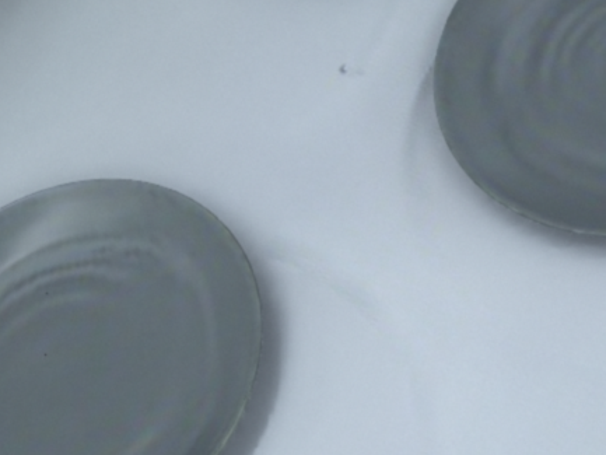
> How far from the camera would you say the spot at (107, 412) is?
84.5 cm
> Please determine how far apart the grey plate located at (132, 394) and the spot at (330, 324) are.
8.9 cm
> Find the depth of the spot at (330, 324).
83.8 cm
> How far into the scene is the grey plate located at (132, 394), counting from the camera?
84.5 cm
